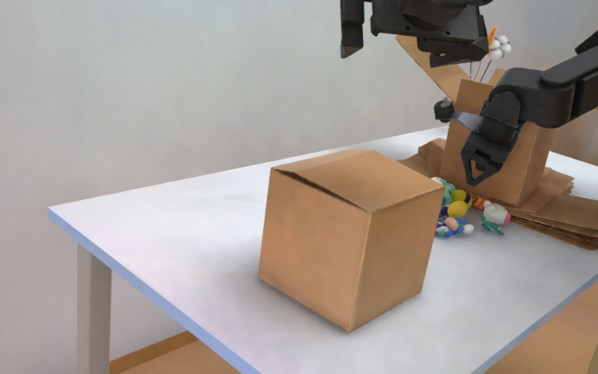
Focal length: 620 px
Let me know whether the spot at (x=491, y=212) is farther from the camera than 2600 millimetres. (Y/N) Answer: N
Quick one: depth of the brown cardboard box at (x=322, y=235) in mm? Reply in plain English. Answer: From the lens, the brown cardboard box at (x=322, y=235) is about 709 millimetres away.
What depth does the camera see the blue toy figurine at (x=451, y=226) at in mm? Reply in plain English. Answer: Relative to the camera, the blue toy figurine at (x=451, y=226) sits at a depth of 1004 millimetres.
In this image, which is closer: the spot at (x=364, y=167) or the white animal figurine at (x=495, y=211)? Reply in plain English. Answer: Looking at the spot at (x=364, y=167) and the white animal figurine at (x=495, y=211), what sits nearer the lens is the spot at (x=364, y=167).
